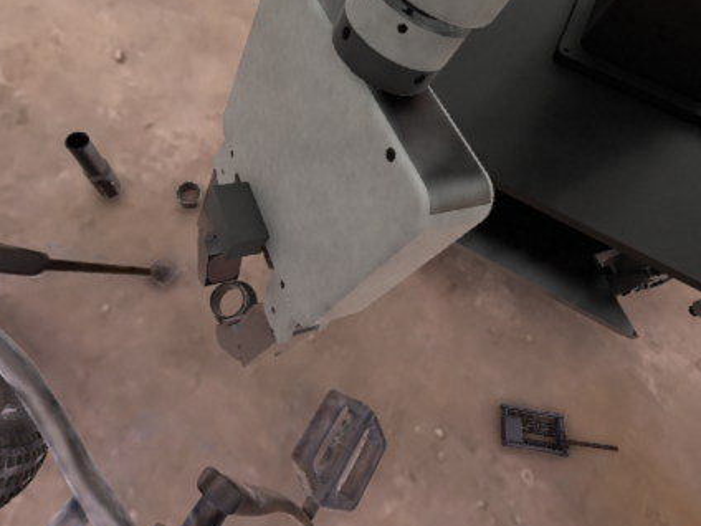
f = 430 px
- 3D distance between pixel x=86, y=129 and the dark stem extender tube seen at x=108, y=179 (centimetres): 14
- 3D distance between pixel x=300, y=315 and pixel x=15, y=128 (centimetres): 65
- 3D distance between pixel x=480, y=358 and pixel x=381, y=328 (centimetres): 14
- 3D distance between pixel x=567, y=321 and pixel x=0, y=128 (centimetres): 88
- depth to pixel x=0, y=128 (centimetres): 60
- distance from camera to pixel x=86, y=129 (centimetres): 62
